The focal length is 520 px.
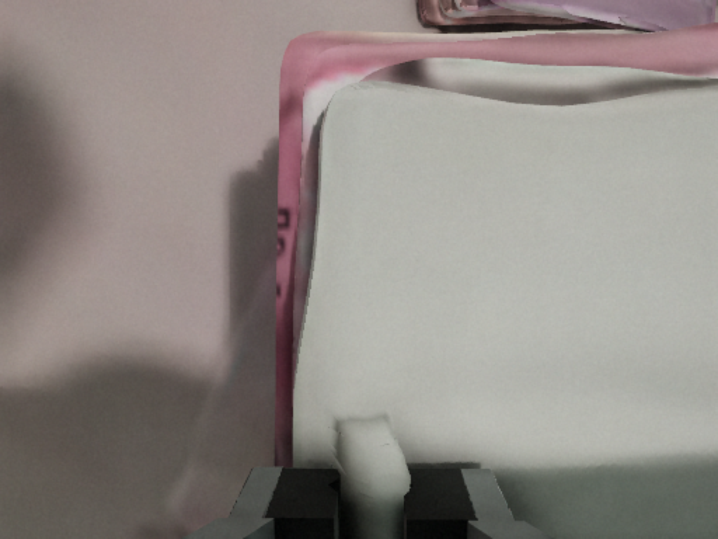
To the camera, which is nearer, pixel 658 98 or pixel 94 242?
pixel 658 98

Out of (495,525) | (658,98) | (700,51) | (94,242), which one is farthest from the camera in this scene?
(94,242)

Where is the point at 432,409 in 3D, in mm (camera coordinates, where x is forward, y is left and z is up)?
(87, -12, -23)

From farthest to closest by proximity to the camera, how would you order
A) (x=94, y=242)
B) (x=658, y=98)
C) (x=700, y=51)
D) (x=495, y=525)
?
(x=94, y=242) > (x=700, y=51) > (x=658, y=98) > (x=495, y=525)

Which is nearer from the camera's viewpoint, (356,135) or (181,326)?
(356,135)

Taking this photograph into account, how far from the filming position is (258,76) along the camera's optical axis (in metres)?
0.220

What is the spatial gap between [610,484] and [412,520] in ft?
0.138

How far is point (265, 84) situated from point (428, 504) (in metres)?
0.191

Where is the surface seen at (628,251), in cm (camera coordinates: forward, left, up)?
(8.8, -4.5, 0.3)

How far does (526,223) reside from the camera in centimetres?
8.5

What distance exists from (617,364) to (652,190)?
0.098 feet

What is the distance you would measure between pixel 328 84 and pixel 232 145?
13.3 cm

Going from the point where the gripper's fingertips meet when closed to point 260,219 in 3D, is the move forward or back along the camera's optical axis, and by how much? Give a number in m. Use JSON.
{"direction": "forward", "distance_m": 0.136}

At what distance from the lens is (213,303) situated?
22.5 cm

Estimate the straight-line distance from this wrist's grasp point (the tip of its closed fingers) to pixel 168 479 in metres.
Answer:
0.170

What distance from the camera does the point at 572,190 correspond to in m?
0.086

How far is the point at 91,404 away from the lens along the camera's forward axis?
0.219m

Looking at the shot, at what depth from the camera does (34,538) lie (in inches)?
8.62

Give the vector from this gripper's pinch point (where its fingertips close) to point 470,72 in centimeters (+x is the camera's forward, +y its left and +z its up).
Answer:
(0.2, -1.7, 7.5)

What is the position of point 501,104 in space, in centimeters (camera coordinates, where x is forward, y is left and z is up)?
(8.8, -2.4, 2.8)

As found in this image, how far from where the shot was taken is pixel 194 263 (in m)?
0.222

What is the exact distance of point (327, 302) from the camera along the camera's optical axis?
0.085m

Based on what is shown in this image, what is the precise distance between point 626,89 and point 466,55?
0.100 ft

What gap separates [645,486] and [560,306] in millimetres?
37

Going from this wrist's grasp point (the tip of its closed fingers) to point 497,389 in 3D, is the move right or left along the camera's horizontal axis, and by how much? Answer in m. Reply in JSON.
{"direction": "right", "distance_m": 0.021}

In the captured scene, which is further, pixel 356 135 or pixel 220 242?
pixel 220 242

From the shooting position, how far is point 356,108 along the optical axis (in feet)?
0.277
